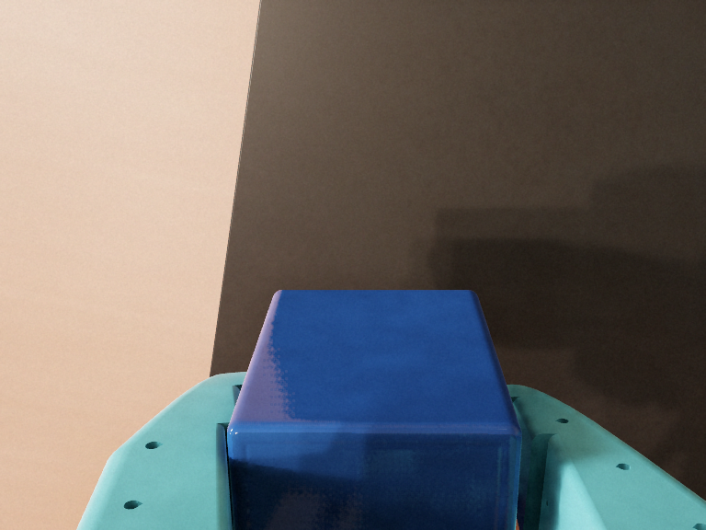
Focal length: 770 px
What's the distance from my viewpoint to pixel (72,272), in cm? A rough figure will do. Close to 16 cm.
In three-dimensional space, how far apart are pixel (649,443) and pixel (341,357), in cm? A rough figure will do. The distance is about 12 cm.
Figure out the depth difference between pixel (649,443) and the closer pixel (341,357)
[cm] A rough figure will do. I'd say 9 cm.
At what distance from the camera does pixel (664,116) appear, in cm? A rough figure will do. Looks like 15 cm.
Distance of pixel (664,116) relative to pixel (607,303), in cm? A rough figure will do. About 4 cm apart.
